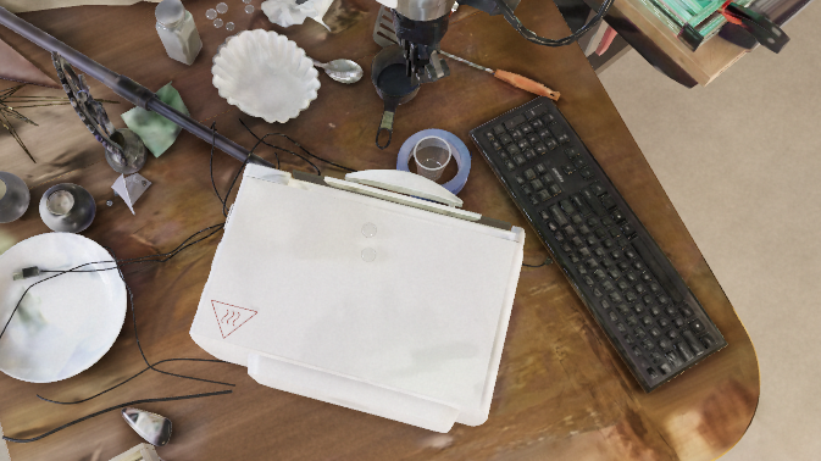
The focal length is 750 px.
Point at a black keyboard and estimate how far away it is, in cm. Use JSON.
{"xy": [565, 166], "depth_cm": 110.2}
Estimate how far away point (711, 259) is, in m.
1.85
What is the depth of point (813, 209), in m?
1.88
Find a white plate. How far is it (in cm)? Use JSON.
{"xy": [38, 340], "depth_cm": 106.9}
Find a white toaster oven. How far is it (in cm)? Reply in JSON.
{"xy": [279, 303], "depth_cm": 87.0}
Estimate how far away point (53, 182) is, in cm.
114.5
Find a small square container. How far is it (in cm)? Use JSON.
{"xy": [177, 26], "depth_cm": 111.0}
